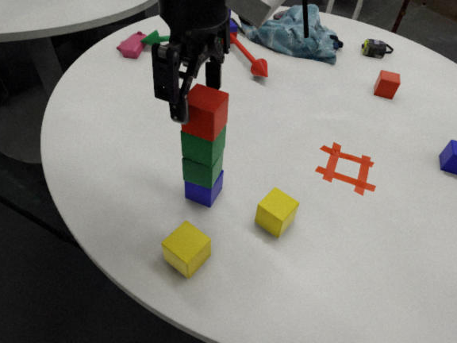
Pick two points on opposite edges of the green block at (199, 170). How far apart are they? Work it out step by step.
Actual size ~ 6.5 cm
Opposite edges: (182, 171), (222, 169)
Apparent size = sqrt((222 - 182)**2 + (171 - 169)**2) = 40 px
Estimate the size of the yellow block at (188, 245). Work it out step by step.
Actual size ~ 6.7 cm
Opposite edges: (171, 265), (202, 231)
Apparent size = sqrt((202 - 171)**2 + (265 - 231)**2) = 46 px
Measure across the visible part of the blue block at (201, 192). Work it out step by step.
Actual size ~ 6.6 cm
Opposite edges: (184, 197), (221, 187)
Apparent size = sqrt((221 - 184)**2 + (197 - 187)**2) = 38 px
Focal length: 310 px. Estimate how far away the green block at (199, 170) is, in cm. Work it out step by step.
Distance from the camera = focal length * actual size / apparent size = 310 * 6.5 / 40 = 50.4 cm
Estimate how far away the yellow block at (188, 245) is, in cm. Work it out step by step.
Distance from the camera = focal length * actual size / apparent size = 310 * 6.7 / 46 = 45.2 cm
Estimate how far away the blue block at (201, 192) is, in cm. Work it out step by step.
Distance from the camera = focal length * actual size / apparent size = 310 * 6.6 / 38 = 53.8 cm
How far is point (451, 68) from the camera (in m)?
0.997
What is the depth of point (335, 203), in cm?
57.5
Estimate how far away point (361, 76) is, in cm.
90.1
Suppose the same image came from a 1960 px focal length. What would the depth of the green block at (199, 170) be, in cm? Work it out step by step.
Distance from the camera = focal length * actual size / apparent size = 1960 * 6.5 / 40 = 318.5 cm
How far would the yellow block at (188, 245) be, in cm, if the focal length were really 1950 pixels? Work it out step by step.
Distance from the camera = focal length * actual size / apparent size = 1950 * 6.7 / 46 = 284.0 cm
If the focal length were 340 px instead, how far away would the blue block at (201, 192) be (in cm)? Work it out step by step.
Distance from the camera = focal length * actual size / apparent size = 340 * 6.6 / 38 = 59.1 cm
